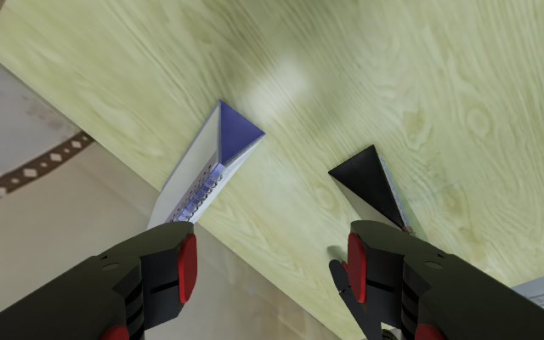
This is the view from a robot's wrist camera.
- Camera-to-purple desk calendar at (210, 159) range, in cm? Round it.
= 19
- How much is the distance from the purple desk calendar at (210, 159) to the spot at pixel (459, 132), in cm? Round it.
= 38
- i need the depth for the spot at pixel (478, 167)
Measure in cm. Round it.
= 36
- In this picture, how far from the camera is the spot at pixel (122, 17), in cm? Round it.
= 26
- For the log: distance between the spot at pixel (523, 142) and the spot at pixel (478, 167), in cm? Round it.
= 7
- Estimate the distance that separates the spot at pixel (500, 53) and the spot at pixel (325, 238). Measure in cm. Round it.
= 39
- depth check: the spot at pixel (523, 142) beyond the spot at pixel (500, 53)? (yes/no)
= yes
